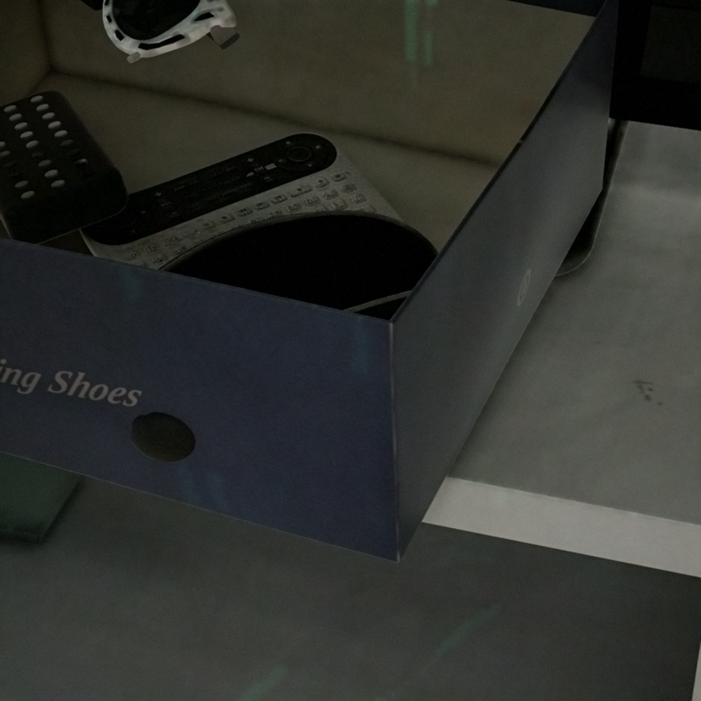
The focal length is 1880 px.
The camera sees the spot at pixel x=398, y=584 at a depth of 39.4 inches.
In the real scene, the spot at pixel x=377, y=562 and the spot at pixel x=96, y=680 are separated by 6.7 inches, point to point.
Between the spot at pixel x=247, y=256 and the spot at pixel x=377, y=562, the one more in the foreground is the spot at pixel x=247, y=256.
The range from the camera to the spot at pixel x=239, y=96 is 37.8 inches.
